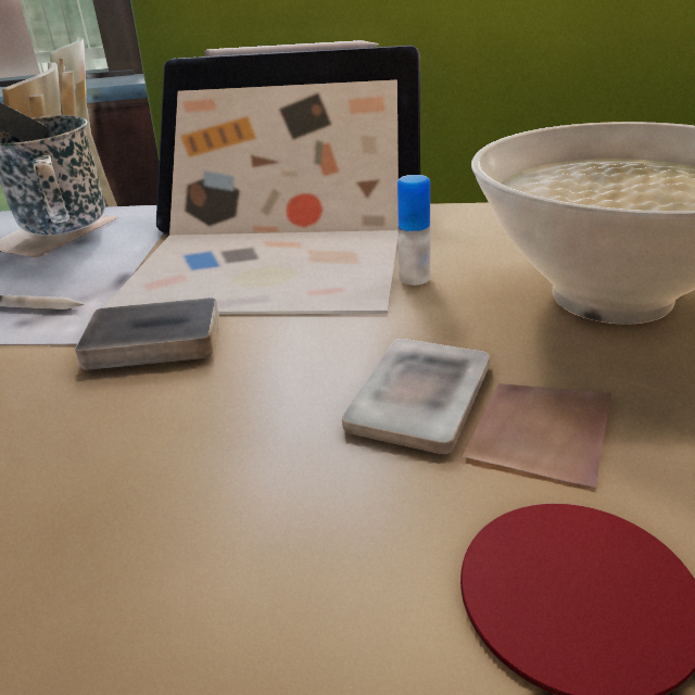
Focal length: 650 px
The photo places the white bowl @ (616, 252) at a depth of 36.1 centimetres.
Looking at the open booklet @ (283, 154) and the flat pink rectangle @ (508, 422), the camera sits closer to the flat pink rectangle.
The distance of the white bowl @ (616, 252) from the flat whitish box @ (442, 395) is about 12.5 centimetres.
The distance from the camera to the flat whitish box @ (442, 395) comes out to 36.3 centimetres.
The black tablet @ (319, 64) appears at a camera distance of 62.9 centimetres.
